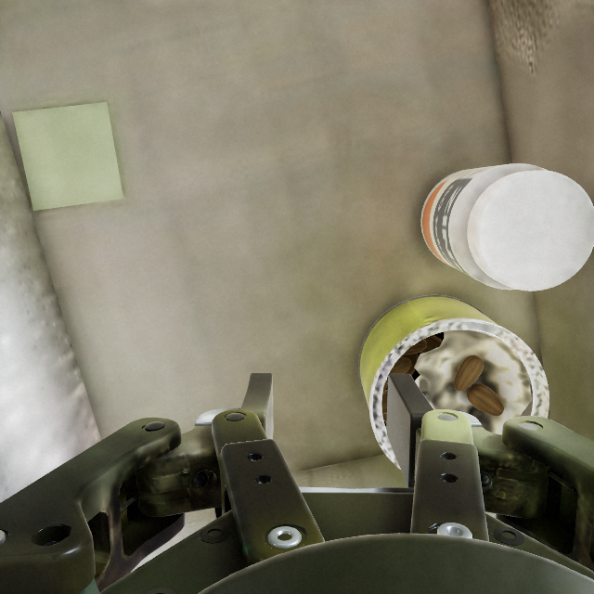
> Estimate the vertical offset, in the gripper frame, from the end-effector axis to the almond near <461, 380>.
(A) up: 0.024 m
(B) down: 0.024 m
B
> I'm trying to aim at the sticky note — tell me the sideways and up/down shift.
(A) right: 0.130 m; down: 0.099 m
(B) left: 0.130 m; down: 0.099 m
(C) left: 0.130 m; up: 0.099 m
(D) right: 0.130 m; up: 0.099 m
C
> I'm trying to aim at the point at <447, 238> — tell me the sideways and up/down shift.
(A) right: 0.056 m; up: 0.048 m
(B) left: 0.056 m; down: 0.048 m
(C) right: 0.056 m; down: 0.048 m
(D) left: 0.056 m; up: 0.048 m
A
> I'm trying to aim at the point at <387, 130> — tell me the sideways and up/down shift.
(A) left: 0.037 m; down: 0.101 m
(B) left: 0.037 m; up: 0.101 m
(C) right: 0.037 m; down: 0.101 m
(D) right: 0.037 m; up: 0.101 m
D
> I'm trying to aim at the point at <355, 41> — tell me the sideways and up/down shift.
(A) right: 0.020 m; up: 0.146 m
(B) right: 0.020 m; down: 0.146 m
A
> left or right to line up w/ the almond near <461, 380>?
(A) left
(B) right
B
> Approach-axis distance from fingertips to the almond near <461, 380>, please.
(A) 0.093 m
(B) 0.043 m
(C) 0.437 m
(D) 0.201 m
A
